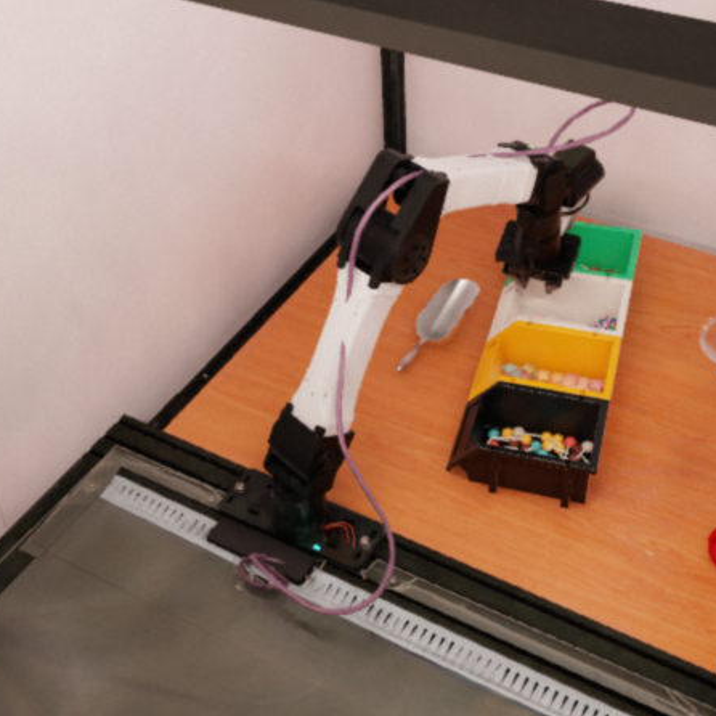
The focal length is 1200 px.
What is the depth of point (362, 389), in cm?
164.3
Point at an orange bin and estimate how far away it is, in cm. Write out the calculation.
Location: (559, 349)
Edge pixels: (480, 360), (618, 358)
Apparent size = √((618 - 480)² + (360 - 358)²) = 138 px
Actual size ≈ 18.6 cm
Depth = focal length · actual size / apparent size = 1200 · 18.6 / 138 = 161.7 cm
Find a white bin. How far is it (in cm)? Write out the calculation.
Location: (591, 289)
Edge pixels: (497, 307), (629, 304)
Apparent size = √((629 - 497)² + (307 - 304)²) = 132 px
Actual size ≈ 18.6 cm
Depth = focal length · actual size / apparent size = 1200 · 18.6 / 132 = 169.1 cm
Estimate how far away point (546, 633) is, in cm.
132.2
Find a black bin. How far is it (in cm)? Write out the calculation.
Location: (593, 411)
Edge pixels: (517, 491), (538, 387)
Apparent size = √((538 - 517)² + (491 - 387)²) = 106 px
Actual size ≈ 13.2 cm
Depth = focal length · actual size / apparent size = 1200 · 13.2 / 106 = 149.4 cm
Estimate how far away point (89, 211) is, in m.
1.440
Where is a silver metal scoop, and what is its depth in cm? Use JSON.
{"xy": [448, 307], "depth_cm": 173.3}
